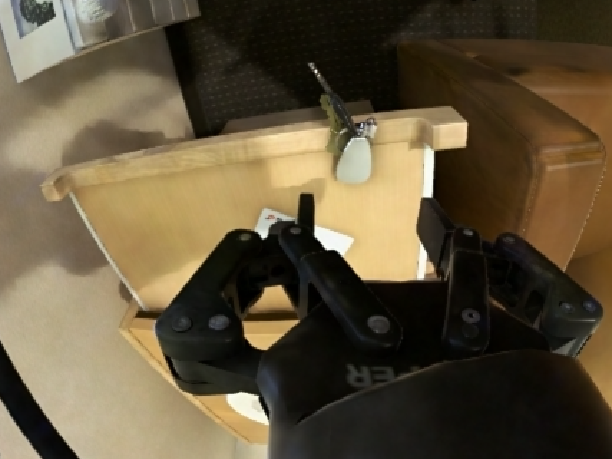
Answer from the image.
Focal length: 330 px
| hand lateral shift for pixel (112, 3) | Left: 255 millimeters |
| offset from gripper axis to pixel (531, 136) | Right: 178 millimeters, then up: 19 millimeters |
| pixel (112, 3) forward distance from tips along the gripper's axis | 177 millimeters |
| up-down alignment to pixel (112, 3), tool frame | Up: 158 millimeters |
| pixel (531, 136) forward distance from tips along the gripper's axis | 104 millimeters |
